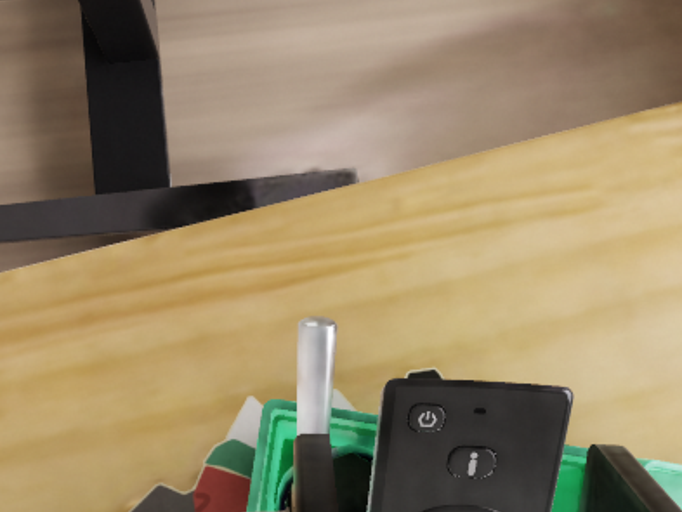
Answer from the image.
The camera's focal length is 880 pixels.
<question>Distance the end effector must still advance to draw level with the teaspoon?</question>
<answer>1.4 cm</answer>
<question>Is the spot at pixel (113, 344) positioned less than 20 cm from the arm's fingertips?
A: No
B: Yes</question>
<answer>B</answer>
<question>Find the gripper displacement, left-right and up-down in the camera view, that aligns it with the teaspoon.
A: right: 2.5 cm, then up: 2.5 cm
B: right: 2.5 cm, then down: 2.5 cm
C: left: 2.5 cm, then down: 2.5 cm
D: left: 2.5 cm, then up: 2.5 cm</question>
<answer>D</answer>
